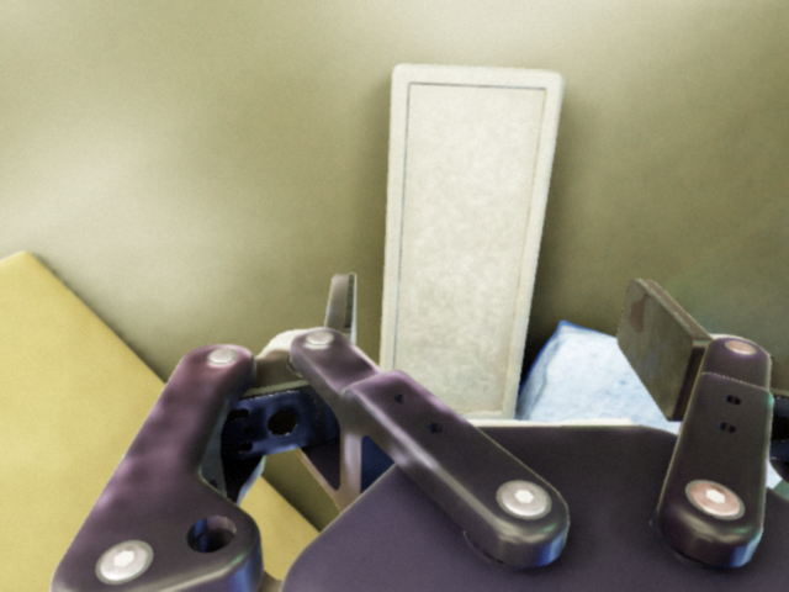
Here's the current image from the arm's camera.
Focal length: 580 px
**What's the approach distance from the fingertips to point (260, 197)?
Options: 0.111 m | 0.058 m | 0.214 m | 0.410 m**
0.058 m

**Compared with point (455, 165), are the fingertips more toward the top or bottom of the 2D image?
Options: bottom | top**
bottom

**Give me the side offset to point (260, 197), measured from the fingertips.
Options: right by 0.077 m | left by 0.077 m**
left by 0.077 m

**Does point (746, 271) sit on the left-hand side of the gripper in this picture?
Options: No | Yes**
No

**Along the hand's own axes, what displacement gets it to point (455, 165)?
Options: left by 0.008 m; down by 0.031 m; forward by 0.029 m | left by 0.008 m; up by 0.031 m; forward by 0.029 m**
left by 0.008 m; up by 0.031 m; forward by 0.029 m

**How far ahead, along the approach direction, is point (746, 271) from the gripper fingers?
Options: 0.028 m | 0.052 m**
0.052 m

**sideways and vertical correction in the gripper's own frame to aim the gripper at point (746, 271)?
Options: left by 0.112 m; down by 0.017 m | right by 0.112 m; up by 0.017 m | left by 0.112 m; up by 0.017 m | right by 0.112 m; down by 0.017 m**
right by 0.112 m; down by 0.017 m

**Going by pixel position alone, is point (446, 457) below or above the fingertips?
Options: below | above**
below

